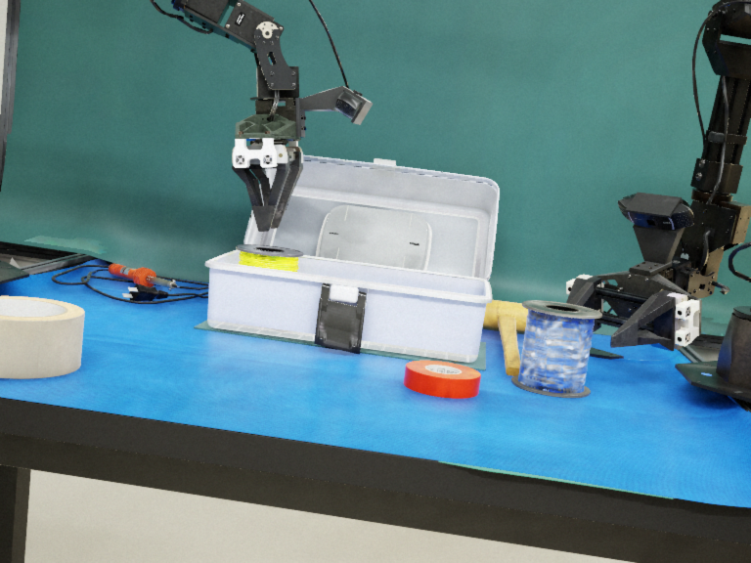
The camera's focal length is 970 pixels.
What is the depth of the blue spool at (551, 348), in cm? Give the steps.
True size: about 6.7 cm
Edges: (523, 344), (589, 354)
Size in the image = sqrt((589 - 523)^2 + (354 - 344)^2) = 67 px
Depth = focal length * true size / size in the image = 970 * 6.7 / 67 = 97.0 cm
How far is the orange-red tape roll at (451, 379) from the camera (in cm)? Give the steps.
True size: about 7.2 cm
Edges: (405, 374), (480, 384)
Size in the image = sqrt((480 - 405)^2 + (384 - 374)^2) = 76 px
Depth = focal length * true size / size in the image = 970 * 7.2 / 76 = 91.9 cm
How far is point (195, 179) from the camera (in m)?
1.439
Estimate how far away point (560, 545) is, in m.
0.801
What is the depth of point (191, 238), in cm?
143.7
